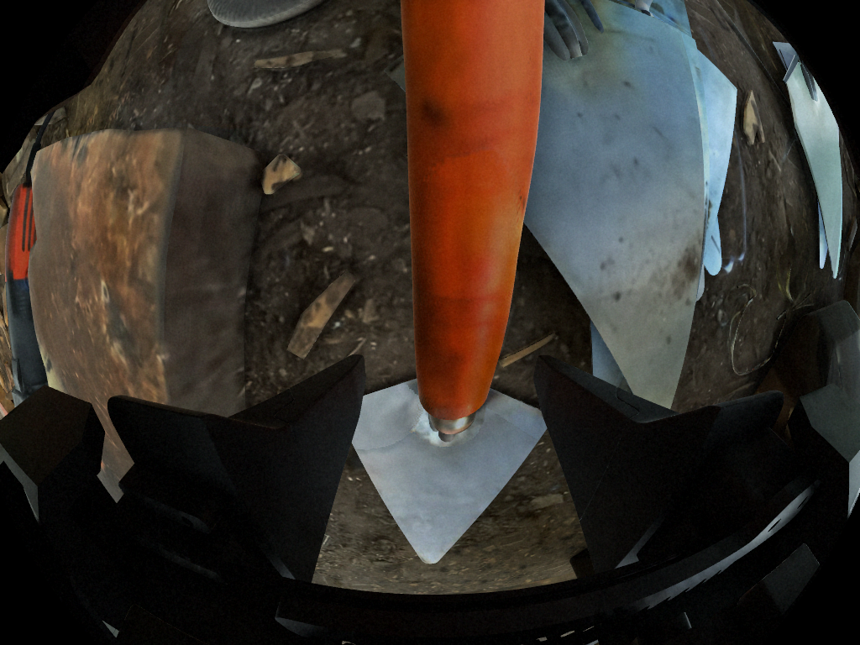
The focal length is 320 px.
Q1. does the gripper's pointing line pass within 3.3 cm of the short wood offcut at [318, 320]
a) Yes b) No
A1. b

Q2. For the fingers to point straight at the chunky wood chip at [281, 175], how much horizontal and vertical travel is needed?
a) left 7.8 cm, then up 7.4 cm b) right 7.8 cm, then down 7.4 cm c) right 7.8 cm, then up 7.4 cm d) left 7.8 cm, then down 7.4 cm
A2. a

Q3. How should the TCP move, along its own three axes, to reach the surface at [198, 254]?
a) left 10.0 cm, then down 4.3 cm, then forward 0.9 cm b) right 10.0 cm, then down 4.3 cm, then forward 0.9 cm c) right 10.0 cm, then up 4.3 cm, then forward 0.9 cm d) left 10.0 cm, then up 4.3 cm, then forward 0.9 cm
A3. d

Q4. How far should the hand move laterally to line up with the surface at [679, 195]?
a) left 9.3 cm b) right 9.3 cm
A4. b

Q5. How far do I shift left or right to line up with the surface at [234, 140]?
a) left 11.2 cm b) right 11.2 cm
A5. a

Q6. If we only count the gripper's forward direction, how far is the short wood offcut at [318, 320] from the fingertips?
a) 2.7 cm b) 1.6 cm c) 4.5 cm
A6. c

